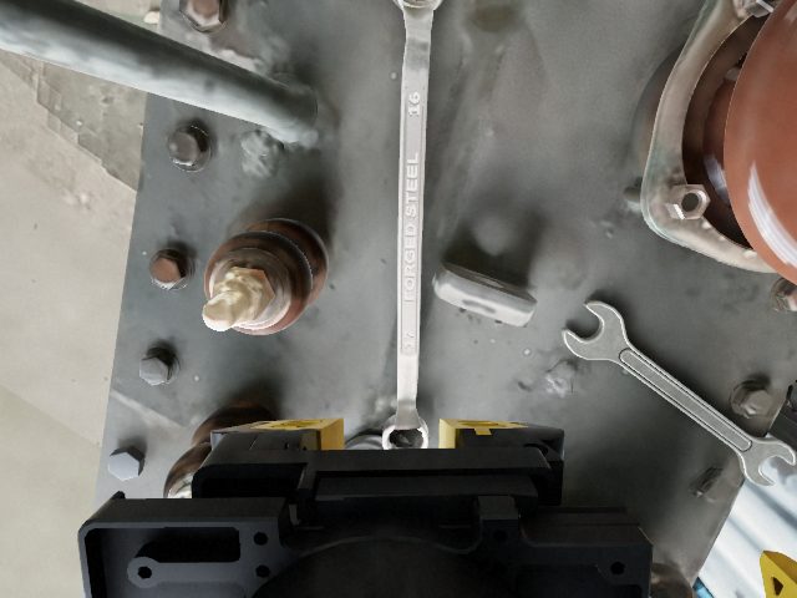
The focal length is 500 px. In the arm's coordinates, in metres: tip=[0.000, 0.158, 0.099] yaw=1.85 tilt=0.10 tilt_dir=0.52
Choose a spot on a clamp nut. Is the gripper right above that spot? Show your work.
Clamp nut: pixel (675, 199)
Going straight down, the gripper lands at: (389, 338)
Error right in the picture ≈ 0.127 m
Error up in the picture ≈ 0.083 m
Picture right, in the arm's axes = (cos(yaw), sin(yaw)) = (cos(1.85), sin(1.85)) = (-0.276, 0.961)
Picture up, in the arm's axes = (-sin(yaw), cos(yaw)) = (-0.961, -0.276)
Move = error right × picture right + error up × picture up = 0.127 × (-0.276, 0.961) + 0.083 × (-0.961, -0.276) = (-0.115, 0.099) m
Goal = tip + move = (0.000, 0.158) + (-0.115, 0.099) = (-0.115, 0.257) m
Distance to move = √((-0.115)² + 0.099²) = 0.152 m
Lined up (within 0.02 m)? 0.152 ≥ 0.02, so no
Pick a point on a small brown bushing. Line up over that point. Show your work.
Small brown bushing: pixel (275, 264)
Going straight down, the gripper lands at: (389, 338)
Error right in the picture ≈ -0.048 m
Error up in the picture ≈ 0.057 m
Picture right, in the arm's axes = (cos(yaw), sin(yaw)) = (cos(1.85), sin(1.85)) = (-0.276, 0.961)
Picture up, in the arm's axes = (-sin(yaw), cos(yaw)) = (-0.961, -0.276)
Move = error right × picture right + error up × picture up = -0.048 × (-0.276, 0.961) + 0.057 × (-0.961, -0.276) = (-0.042, -0.062) m
Goal = tip + move = (0.000, 0.158) + (-0.042, -0.062) = (-0.042, 0.096) m
Distance to move = √((-0.042)² + (-0.062)²) = 0.075 m
Lined up already (within 0.02 m)? 0.075 ≥ 0.02, so no
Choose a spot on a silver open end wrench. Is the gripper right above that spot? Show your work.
Silver open end wrench: pixel (612, 339)
Going straight down, the gripper lands at: (389, 338)
Error right in the picture ≈ 0.130 m
Error up in the picture ≈ 0.000 m
Picture right, in the arm's axes = (cos(yaw), sin(yaw)) = (cos(1.85), sin(1.85)) = (-0.276, 0.961)
Picture up, in the arm's axes = (-sin(yaw), cos(yaw)) = (-0.961, -0.276)
Move = error right × picture right + error up × picture up = 0.130 × (-0.276, 0.961) + 0.000 × (-0.961, -0.276) = (-0.036, 0.125) m
Goal = tip + move = (0.000, 0.158) + (-0.036, 0.125) = (-0.036, 0.283) m
Distance to move = √((-0.036)² + 0.125²) = 0.130 m
Lined up (within 0.02 m)? 0.130 ≥ 0.02, so no
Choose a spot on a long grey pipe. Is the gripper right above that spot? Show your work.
Long grey pipe: pixel (137, 60)
Going straight down, the gripper lands at: (389, 338)
Error right in the picture ≈ -0.091 m
Error up in the picture ≈ 0.135 m
Picture right, in the arm's axes = (cos(yaw), sin(yaw)) = (cos(1.85), sin(1.85)) = (-0.276, 0.961)
Picture up, in the arm's axes = (-sin(yaw), cos(yaw)) = (-0.961, -0.276)
Move = error right × picture right + error up × picture up = -0.091 × (-0.276, 0.961) + 0.135 × (-0.961, -0.276) = (-0.105, -0.125) m
Goal = tip + move = (0.000, 0.158) + (-0.105, -0.125) = (-0.105, 0.033) m
Distance to move = √((-0.105)² + (-0.125)²) = 0.163 m
Lined up (within 0.02 m)? 0.163 ≥ 0.02, so no
